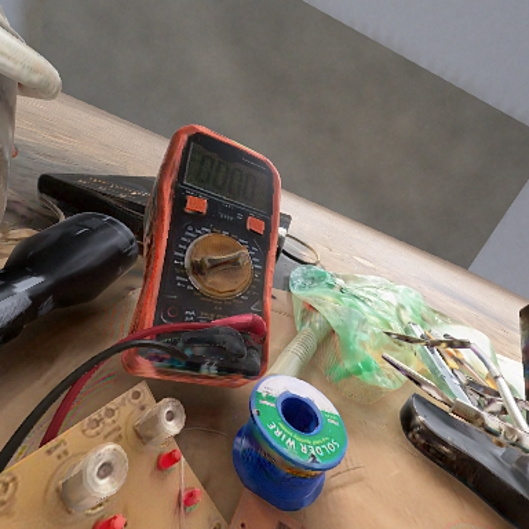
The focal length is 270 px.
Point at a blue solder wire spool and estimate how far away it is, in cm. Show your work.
Location: (307, 440)
Opposite edges: (249, 417), (329, 469)
Size in the image = √((329 − 249)² + (469 − 417)²) = 95 px
Actual size ≈ 4.4 cm
Distance from the camera = focal length × actual size ÷ size in the image = 270 × 4.4 ÷ 95 = 12.5 cm
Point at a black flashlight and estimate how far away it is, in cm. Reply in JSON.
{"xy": [64, 274], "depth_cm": 16.8}
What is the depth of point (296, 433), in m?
0.131
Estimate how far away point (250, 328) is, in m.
0.151
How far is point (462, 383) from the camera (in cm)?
31.8
